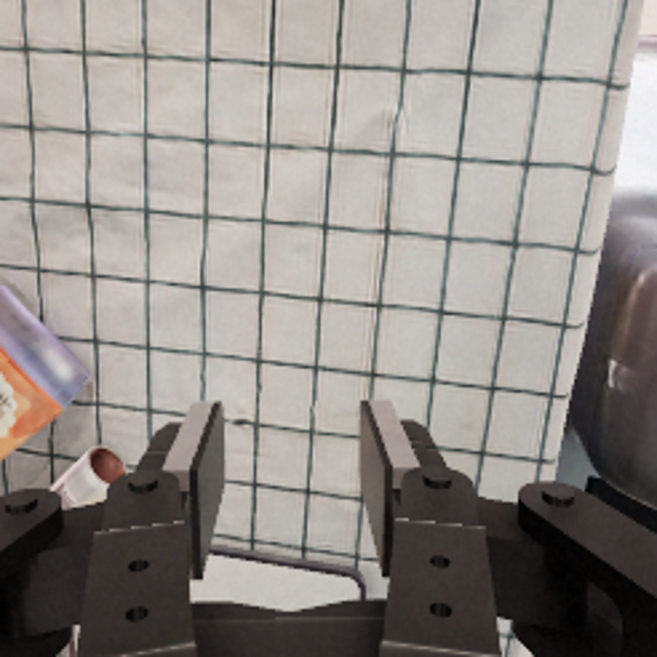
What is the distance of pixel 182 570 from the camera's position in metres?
0.08

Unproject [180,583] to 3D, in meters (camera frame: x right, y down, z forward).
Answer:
(-0.018, 0.030, 0.081)

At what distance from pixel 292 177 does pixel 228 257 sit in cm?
6.7

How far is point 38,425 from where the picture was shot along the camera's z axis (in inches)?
16.58

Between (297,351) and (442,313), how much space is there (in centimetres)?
9.6

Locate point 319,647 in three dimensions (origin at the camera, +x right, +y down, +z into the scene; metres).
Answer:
(-0.001, 0.036, 0.080)

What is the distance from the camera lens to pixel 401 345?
431mm

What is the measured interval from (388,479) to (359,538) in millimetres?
382

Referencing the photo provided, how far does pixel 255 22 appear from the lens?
1.213 ft

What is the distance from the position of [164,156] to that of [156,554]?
0.35 metres

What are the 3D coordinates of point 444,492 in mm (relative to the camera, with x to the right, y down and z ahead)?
(19, 26, 113)

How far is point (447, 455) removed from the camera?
17.93 inches

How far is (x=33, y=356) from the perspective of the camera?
0.43 meters

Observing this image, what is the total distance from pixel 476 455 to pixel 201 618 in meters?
0.39

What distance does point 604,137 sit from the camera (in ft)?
1.23

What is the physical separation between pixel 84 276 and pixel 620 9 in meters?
0.36

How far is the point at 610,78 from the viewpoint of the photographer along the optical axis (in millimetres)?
363

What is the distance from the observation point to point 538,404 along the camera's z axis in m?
0.44
